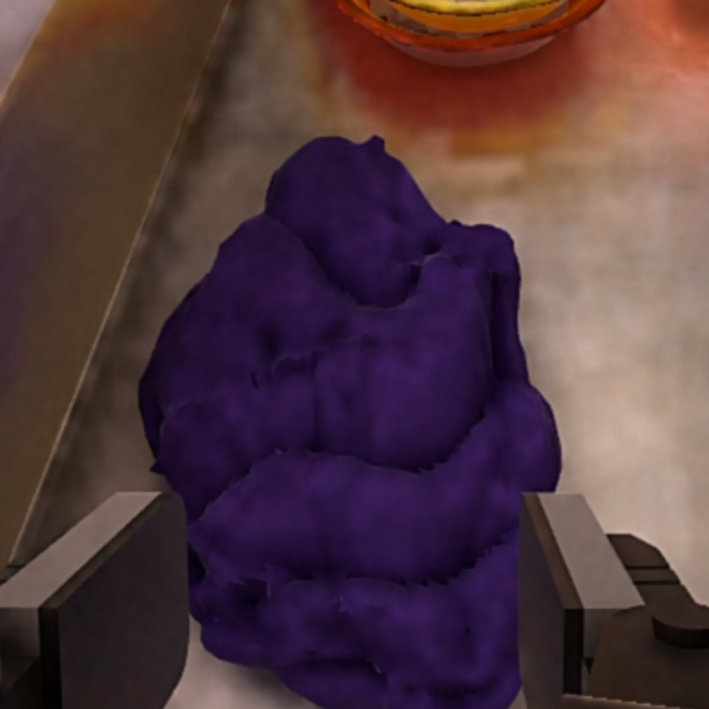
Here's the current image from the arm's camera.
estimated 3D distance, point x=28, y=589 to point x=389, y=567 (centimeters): 18.8
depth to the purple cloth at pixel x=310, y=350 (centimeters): 29.4
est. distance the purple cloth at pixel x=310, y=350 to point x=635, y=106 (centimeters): 18.5
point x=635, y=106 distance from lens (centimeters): 39.0
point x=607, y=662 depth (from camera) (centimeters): 6.7
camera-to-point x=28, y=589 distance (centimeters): 8.7
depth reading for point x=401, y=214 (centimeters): 32.7
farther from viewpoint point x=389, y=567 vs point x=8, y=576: point x=389, y=567
